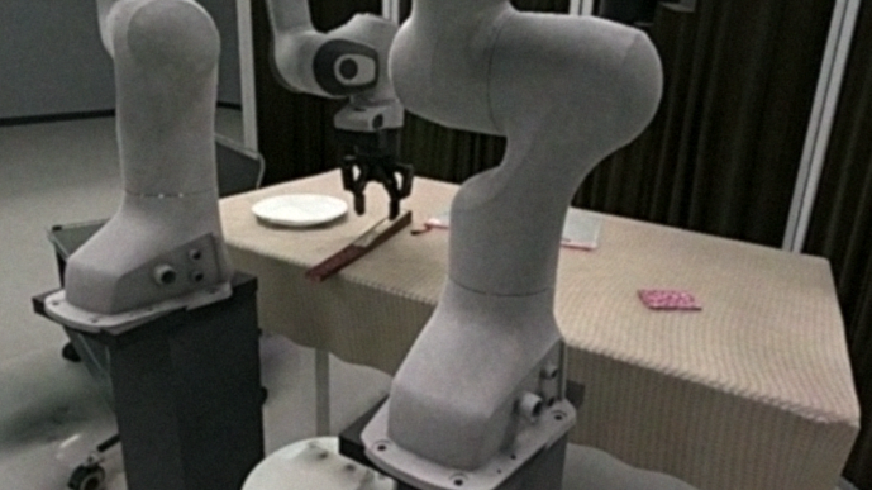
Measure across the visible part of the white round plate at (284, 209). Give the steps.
Physical size ≈ 17.4 cm
Edges: (252, 210), (345, 210)
Size in pixels = 345 - 252 = 93 px
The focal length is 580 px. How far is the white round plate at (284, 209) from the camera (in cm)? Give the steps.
Depth = focal length × physical size / size in pixels = 580 × 17.4 / 93 = 108.5 cm
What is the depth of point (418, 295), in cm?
87.2
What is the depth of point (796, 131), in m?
1.525
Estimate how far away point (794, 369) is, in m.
0.749
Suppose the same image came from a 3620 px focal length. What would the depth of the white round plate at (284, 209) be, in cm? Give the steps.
Depth = focal length × physical size / size in pixels = 3620 × 17.4 / 93 = 677.3 cm
